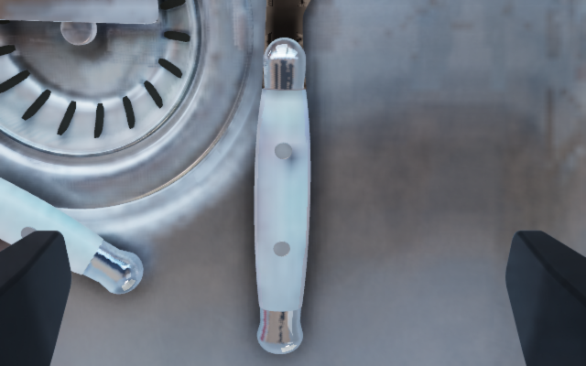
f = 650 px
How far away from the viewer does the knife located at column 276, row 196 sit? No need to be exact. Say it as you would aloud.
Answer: Nineteen centimetres.
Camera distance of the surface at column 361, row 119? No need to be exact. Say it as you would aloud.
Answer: Twenty centimetres.
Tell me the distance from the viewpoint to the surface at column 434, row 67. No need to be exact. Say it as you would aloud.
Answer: Nineteen centimetres.
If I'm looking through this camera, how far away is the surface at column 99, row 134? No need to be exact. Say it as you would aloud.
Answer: Twenty-two centimetres.
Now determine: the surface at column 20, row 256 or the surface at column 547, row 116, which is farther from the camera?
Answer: The surface at column 547, row 116.
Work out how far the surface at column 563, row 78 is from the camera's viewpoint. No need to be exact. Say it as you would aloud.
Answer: Nineteen centimetres.
